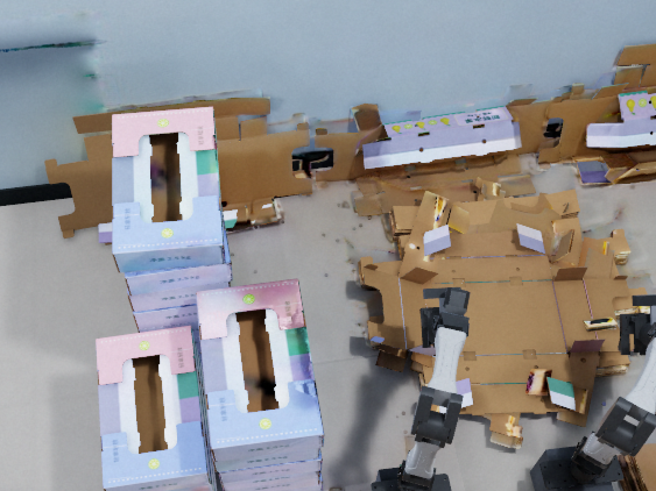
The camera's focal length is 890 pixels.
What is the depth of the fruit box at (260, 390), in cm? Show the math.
Physical size ~ 40.7 cm
Edge pixels: (246, 285), (269, 454)
Size in pixels = sqrt((269 - 246)**2 + (454 - 285)**2) = 171 px
Distance from the camera = focal length * physical size / size in pixels = 890 * 40.7 / 171 = 211.8 cm
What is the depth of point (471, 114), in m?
2.81
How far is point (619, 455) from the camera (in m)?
2.41
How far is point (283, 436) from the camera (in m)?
1.95
